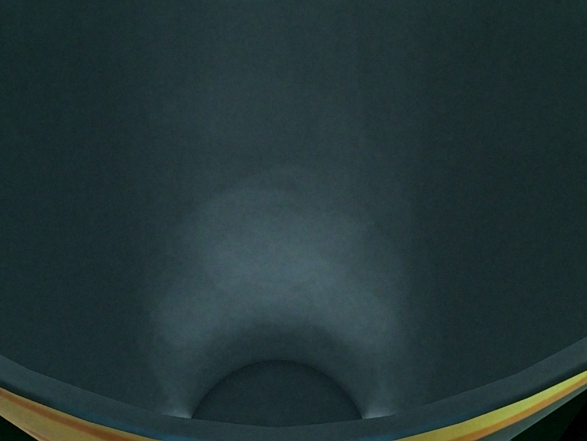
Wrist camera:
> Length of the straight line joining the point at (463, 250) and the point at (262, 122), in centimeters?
4.4 cm
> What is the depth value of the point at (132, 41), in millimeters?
63 mm
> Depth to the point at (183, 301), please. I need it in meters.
0.113 m
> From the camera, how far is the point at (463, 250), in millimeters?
75 mm
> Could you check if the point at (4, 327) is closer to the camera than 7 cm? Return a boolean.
true
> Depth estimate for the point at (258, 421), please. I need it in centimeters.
15.5 cm
